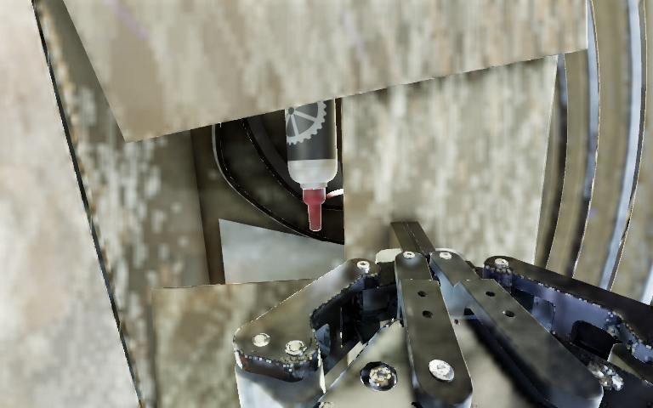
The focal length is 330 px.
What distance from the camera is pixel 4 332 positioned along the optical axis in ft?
0.454

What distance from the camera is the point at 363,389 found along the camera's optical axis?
7.3 centimetres

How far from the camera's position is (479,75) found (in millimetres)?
155

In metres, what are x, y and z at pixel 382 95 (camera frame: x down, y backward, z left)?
(-0.051, -0.153, -0.026)

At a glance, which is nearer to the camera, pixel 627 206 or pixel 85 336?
pixel 85 336

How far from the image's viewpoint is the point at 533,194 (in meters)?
0.175

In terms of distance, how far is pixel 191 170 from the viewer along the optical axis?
0.268m

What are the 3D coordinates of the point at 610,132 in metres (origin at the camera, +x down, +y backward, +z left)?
(-0.041, -0.188, -0.164)

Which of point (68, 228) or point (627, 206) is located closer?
point (68, 228)

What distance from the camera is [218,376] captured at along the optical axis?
0.603 feet

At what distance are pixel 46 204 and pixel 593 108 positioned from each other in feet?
0.959

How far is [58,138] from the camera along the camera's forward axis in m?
0.131

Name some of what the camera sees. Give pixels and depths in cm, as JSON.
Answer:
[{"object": "black curved strap", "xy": [293, 186], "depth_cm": 26.3}, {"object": "white bottle", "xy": [309, 162], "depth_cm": 23.8}]

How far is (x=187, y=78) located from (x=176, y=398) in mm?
170

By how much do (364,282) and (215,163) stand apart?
204 mm

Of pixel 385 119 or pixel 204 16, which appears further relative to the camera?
pixel 385 119

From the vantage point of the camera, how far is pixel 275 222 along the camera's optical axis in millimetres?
292

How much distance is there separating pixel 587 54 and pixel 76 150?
27.4 cm
